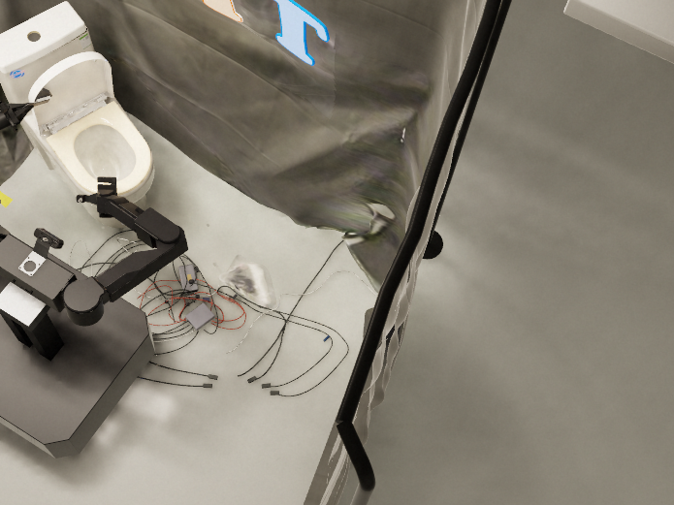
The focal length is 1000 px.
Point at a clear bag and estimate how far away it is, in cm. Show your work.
Location: (258, 286)
Endpoints: (229, 267), (275, 292)
Apparent size = √((275 - 229)² + (292 - 267)²) = 52 px
Actual size ≈ 21.6 cm
Depth = focal length · actual size / apparent size = 1000 · 21.6 / 52 = 415.4 cm
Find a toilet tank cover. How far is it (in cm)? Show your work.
Location: (14, 40)
Endpoints: (28, 19), (46, 54)
Apparent size = √((46 - 28)² + (54 - 19)²) = 39 px
Actual size ≈ 14.2 cm
Depth = focal length · actual size / apparent size = 1000 · 14.2 / 39 = 364.1 cm
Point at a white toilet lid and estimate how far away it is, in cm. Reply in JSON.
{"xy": [46, 98], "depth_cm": 351.5}
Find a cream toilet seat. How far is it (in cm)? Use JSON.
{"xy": [124, 125], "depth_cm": 380.6}
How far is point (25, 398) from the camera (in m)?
3.589
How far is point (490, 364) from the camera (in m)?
4.066
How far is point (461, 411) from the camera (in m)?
3.992
